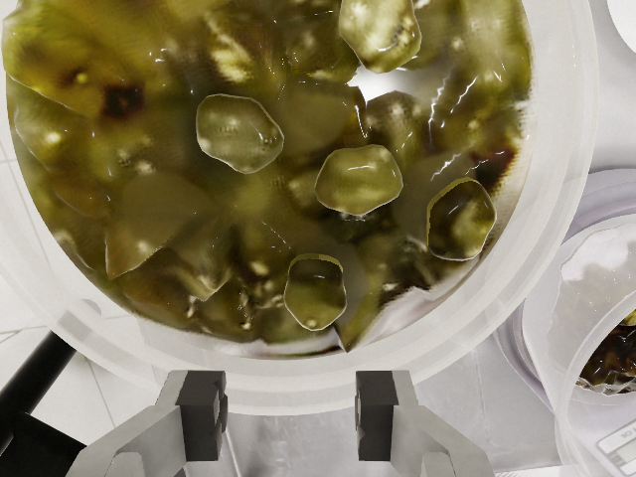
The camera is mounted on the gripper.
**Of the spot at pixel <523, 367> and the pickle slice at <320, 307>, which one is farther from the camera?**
the spot at pixel <523, 367>

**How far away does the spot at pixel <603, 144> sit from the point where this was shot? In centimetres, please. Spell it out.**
thirty-three centimetres

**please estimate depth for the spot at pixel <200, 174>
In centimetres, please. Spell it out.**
eighteen centimetres

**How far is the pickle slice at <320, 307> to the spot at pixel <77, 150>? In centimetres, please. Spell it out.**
ten centimetres

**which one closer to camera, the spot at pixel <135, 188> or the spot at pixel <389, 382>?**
the spot at pixel <389, 382>

